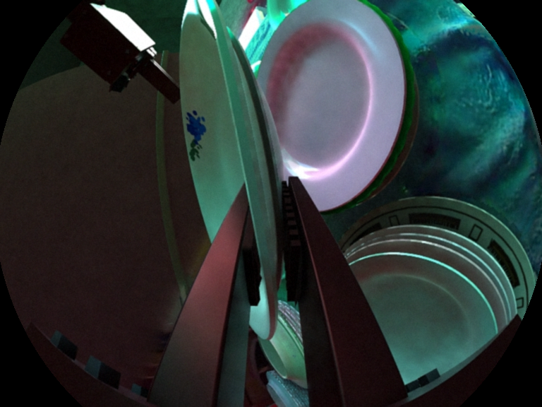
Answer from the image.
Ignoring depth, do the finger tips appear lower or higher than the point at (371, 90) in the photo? Lower
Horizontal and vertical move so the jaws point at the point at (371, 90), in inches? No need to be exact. right by 3, up by 2
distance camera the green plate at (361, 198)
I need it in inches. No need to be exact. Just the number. 5
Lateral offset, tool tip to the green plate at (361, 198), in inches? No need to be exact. right by 3
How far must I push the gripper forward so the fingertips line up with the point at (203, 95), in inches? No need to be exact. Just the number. 4
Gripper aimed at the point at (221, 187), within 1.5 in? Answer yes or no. No
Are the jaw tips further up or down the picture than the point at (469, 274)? Up
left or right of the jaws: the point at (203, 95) left
